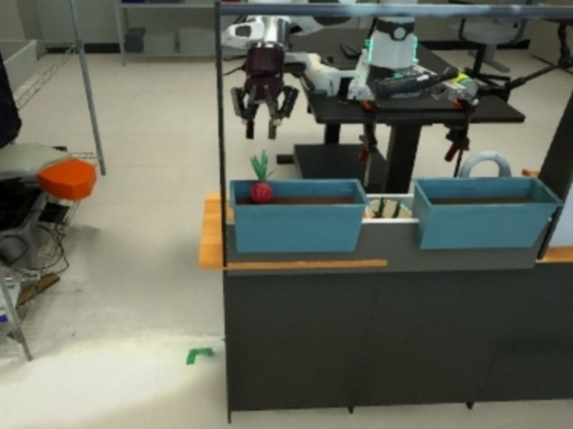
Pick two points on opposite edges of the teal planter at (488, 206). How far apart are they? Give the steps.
Physical size: about 14.2 cm
Endpoints: (488, 177), (488, 247)
Apparent size = 247 - 177 = 70 px
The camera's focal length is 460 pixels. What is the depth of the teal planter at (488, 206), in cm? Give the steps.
Depth = focal length * physical size / apparent size = 460 * 14.2 / 70 = 93.3 cm
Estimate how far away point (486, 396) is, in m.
1.24
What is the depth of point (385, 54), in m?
1.48
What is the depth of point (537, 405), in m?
1.31
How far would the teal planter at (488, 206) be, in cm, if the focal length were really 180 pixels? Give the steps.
Depth = focal length * physical size / apparent size = 180 * 14.2 / 70 = 36.5 cm
